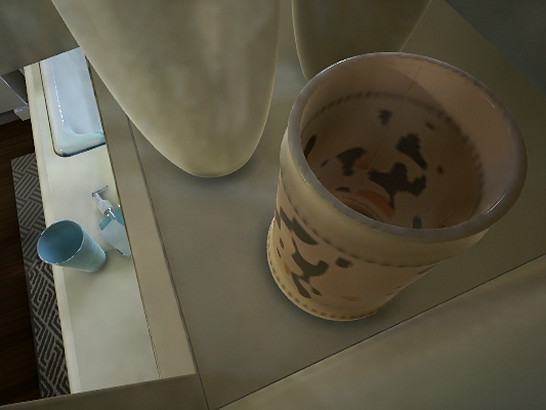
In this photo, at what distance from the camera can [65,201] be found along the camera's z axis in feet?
2.547

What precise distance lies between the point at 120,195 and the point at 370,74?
0.176 m

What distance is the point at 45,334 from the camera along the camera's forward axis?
1.476 metres

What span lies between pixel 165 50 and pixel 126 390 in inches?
4.28

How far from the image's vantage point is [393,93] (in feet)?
0.420

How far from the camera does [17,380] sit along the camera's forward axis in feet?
4.591

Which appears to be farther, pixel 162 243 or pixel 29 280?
pixel 29 280

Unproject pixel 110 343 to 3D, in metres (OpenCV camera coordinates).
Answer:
(-0.329, 0.280, 0.643)

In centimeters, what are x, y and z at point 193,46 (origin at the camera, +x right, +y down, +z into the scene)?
(-2.9, -5.7, 11.6)

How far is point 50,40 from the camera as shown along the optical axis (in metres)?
0.264

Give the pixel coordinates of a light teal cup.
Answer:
(73,240)

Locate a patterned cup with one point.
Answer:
(348,177)

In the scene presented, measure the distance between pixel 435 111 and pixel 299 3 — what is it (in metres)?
0.122

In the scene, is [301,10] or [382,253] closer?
[382,253]

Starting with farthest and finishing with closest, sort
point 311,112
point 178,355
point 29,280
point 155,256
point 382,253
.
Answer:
1. point 29,280
2. point 155,256
3. point 178,355
4. point 311,112
5. point 382,253

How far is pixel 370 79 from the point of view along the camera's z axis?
12.2 centimetres

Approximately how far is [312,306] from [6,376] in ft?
6.135

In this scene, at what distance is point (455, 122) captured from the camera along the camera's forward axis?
0.400ft

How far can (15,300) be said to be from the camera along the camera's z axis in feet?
5.064
